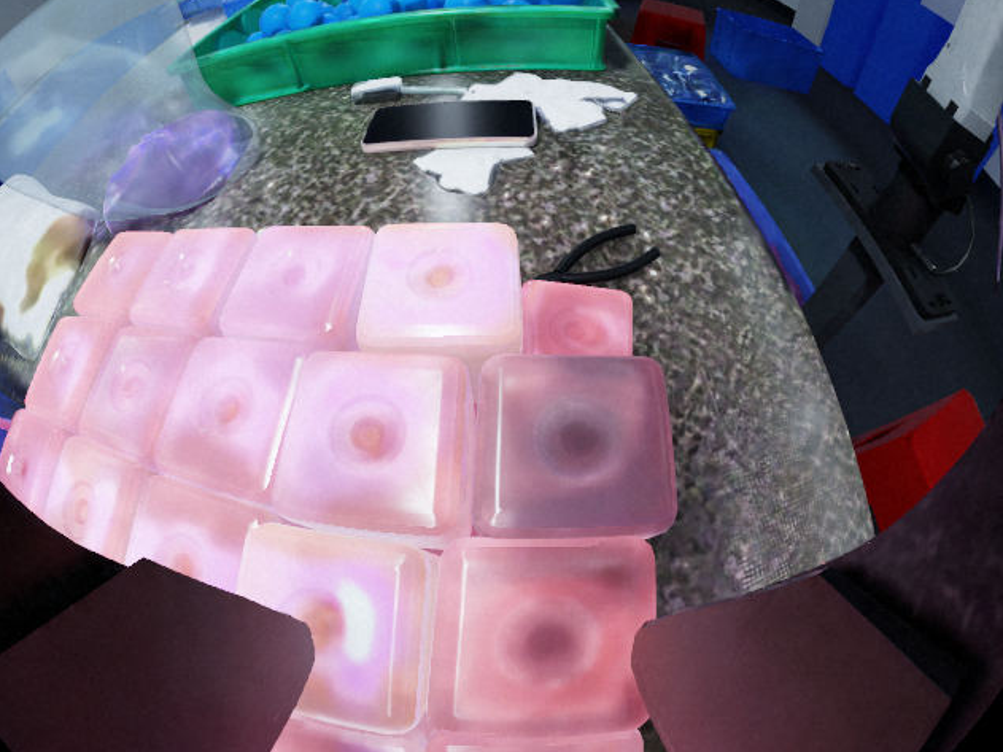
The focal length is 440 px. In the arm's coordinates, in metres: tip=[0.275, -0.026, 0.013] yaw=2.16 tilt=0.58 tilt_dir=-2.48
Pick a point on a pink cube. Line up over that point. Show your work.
Pink cube: at (607, 433)
Going straight down, the gripper lands at: (474, 619)
Error right in the picture ≈ 0.038 m
Error up in the picture ≈ 0.050 m
Picture right, in the arm's axes = (cos(yaw), sin(yaw)) = (cos(2.16), sin(2.16)) = (-0.556, 0.831)
Picture up, in the arm's axes = (-sin(yaw), cos(yaw)) = (-0.831, -0.556)
Move = error right * picture right + error up * picture up = 0.038 * (-0.556, 0.831) + 0.050 * (-0.831, -0.556) = (-0.063, 0.004) m
Target = tip + move = (0.275, -0.026) + (-0.063, 0.004) = (0.212, -0.022) m
Distance to move = sqrt((-0.063)^2 + 0.004^2) = 0.063 m
Lined up before moving (within 0.02 m)? 0.063 >= 0.02, so no
